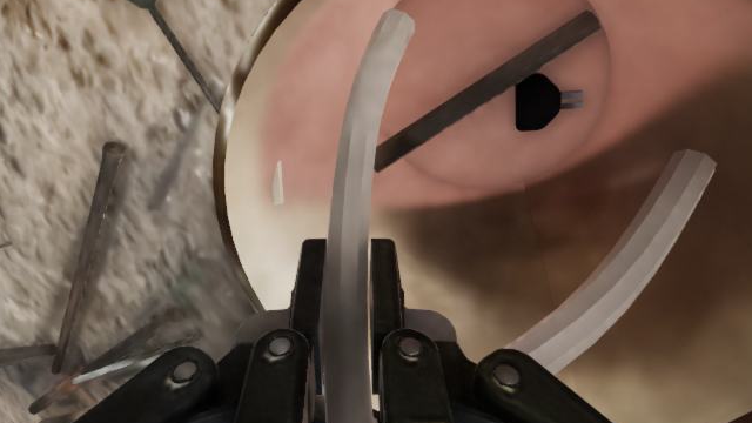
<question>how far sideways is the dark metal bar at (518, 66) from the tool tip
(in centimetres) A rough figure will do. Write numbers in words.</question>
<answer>Right by eleven centimetres</answer>
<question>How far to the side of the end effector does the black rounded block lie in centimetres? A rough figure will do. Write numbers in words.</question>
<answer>Right by thirteen centimetres</answer>
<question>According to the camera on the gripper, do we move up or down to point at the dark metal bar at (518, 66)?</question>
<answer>Up</answer>
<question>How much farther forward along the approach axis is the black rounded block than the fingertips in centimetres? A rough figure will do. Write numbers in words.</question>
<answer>Eighteen centimetres</answer>
